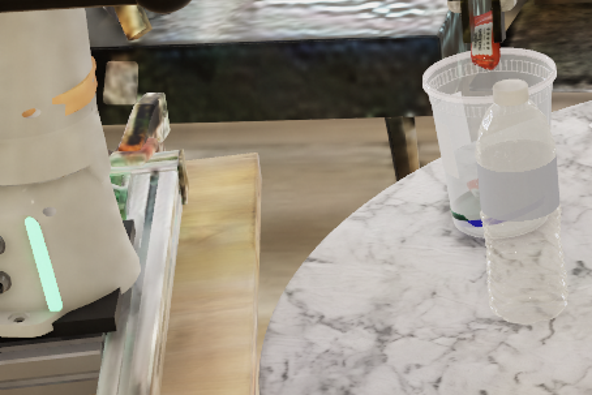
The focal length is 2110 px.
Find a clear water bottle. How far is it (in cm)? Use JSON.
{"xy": [509, 145], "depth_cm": 162.2}
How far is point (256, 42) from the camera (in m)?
3.331
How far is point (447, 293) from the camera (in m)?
1.748
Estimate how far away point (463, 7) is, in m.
1.780
